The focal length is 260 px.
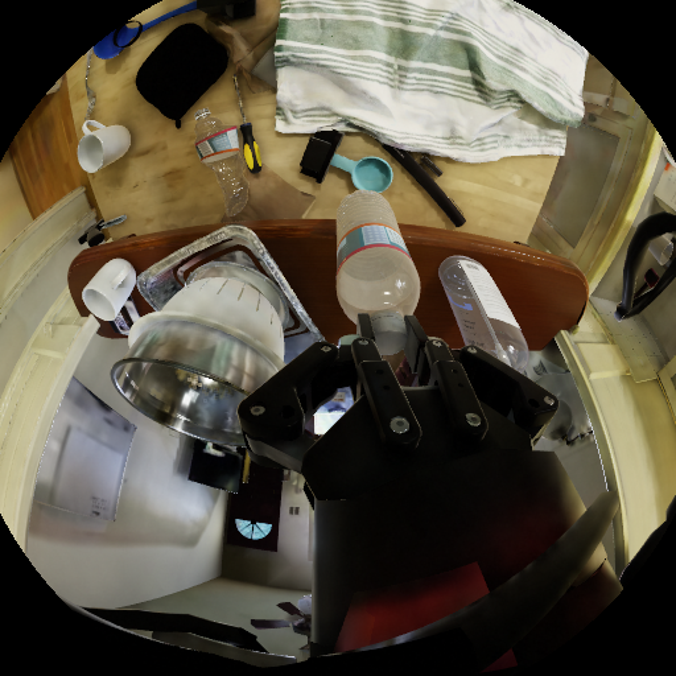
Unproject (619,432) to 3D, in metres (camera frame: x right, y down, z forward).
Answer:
(0.632, 0.212, 0.312)

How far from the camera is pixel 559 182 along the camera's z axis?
25.32 inches

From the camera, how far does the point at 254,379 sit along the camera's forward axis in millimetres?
271

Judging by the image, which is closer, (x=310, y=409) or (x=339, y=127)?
(x=310, y=409)

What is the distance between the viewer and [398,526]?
36 mm

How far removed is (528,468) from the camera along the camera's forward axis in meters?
0.04

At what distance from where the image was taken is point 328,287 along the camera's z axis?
0.43 meters

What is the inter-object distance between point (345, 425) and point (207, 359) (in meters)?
0.21

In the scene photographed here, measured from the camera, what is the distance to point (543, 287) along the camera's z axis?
402 millimetres

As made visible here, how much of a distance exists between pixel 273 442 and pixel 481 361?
98 millimetres

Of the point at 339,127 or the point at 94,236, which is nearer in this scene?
the point at 339,127

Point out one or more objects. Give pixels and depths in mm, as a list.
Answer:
- foil tray (160, 280): 380 mm
- clear water bottle (374, 264): 166 mm
- black pot holder (170, 93): 248 mm
- white colander (226, 312): 298 mm
- clear pump bottle (479, 306): 292 mm

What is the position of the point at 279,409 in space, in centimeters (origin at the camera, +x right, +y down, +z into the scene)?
(-1.9, 2.4, 8.3)

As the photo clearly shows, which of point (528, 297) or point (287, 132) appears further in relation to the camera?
point (528, 297)

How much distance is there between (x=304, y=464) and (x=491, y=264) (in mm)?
439

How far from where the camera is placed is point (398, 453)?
7.0cm

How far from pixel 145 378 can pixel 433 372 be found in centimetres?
42.0

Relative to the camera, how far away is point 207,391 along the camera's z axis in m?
0.43
